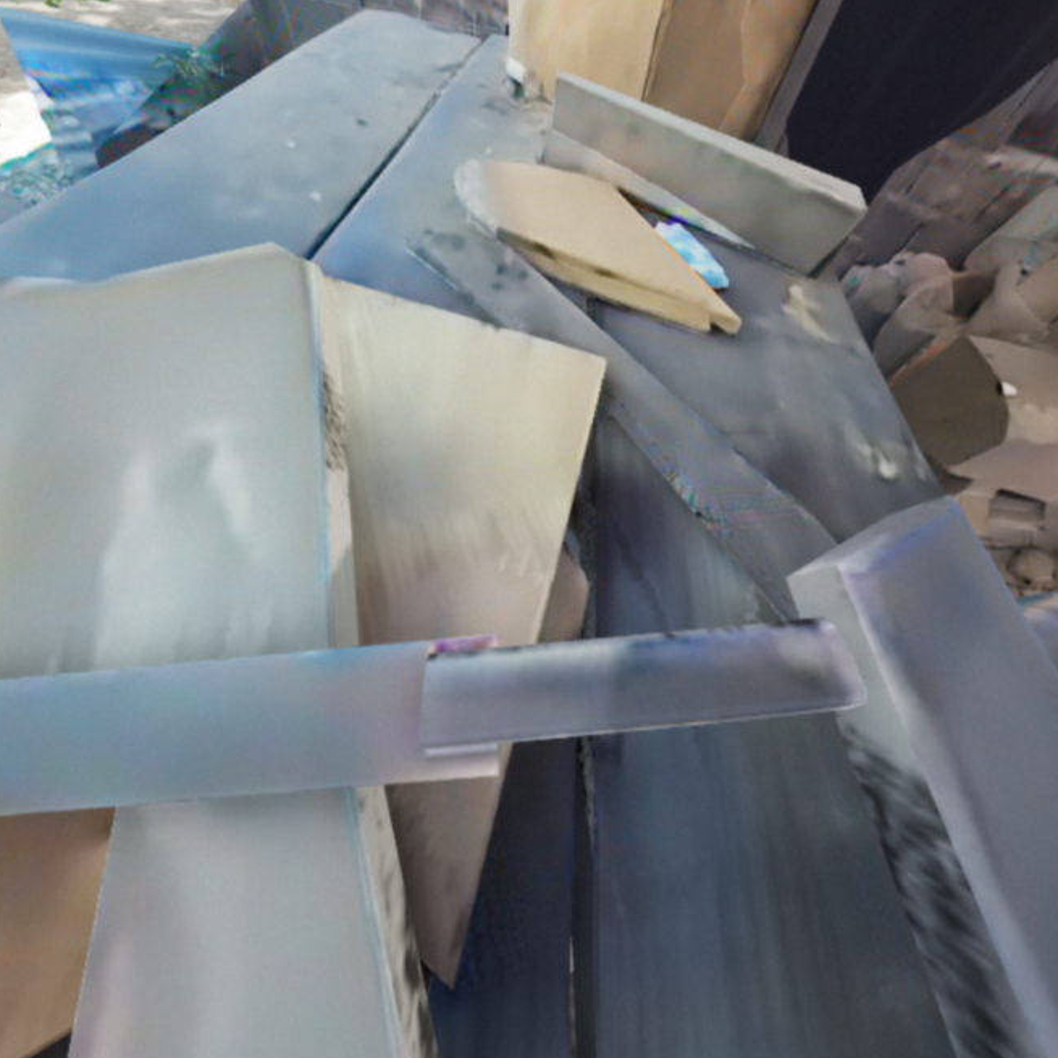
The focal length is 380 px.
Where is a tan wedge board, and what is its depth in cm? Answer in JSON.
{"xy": [591, 223], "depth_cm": 31.6}
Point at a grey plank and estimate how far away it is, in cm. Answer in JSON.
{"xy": [774, 188], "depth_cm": 31.6}
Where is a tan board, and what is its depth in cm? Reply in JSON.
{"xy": [619, 294], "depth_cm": 28.5}
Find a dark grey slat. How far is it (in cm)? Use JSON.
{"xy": [642, 404], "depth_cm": 22.0}
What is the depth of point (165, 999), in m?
0.06
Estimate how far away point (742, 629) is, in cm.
7.0
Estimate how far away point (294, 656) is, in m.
0.07
